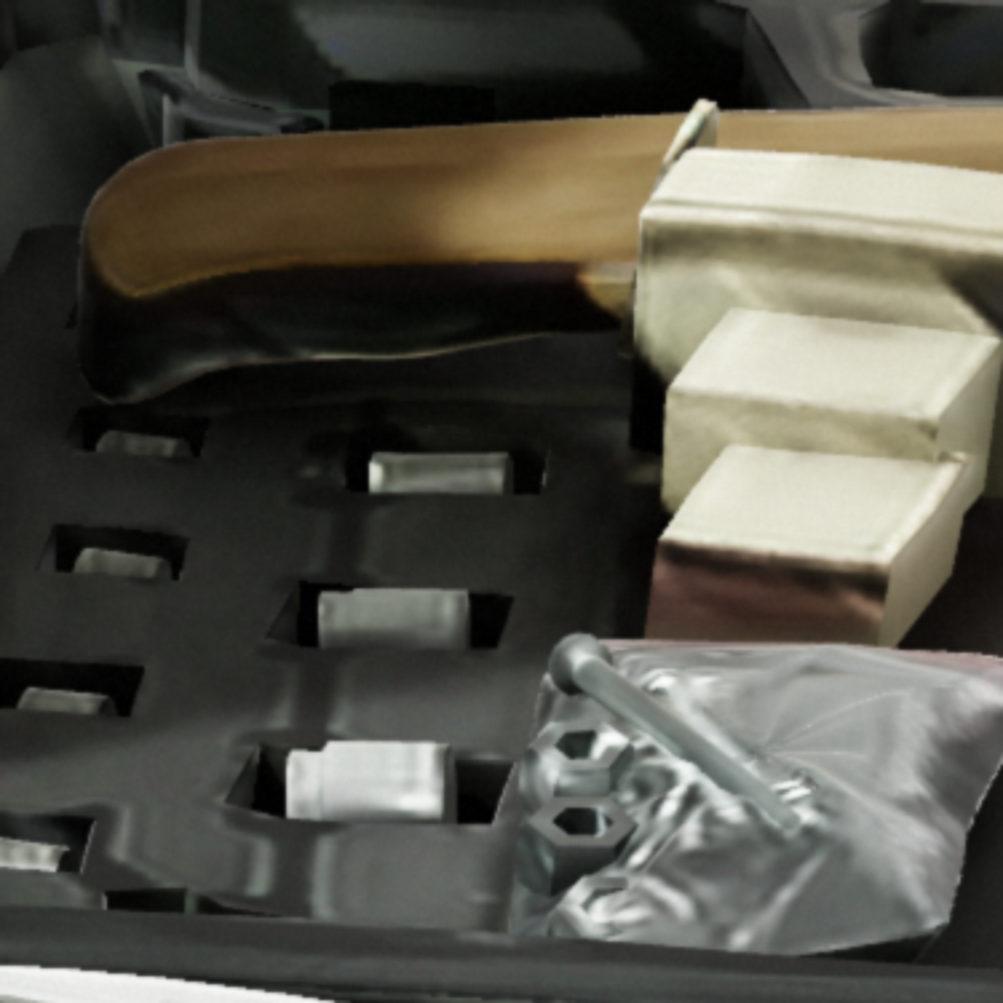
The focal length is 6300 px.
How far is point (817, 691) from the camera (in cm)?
61.5
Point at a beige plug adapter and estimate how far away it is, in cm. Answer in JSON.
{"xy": [822, 477], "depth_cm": 64.6}
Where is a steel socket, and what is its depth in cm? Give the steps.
Location: (426, 619)
Opposite edges: (318, 619), (470, 619)
Size in pixels = 470 - 318 = 152 px
Real size ~ 1.6 cm
Distance = focal length * real size / size in pixels = 6300 * 1.6 / 152 = 66.3 cm
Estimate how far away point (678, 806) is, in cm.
59.4
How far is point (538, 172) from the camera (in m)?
0.699
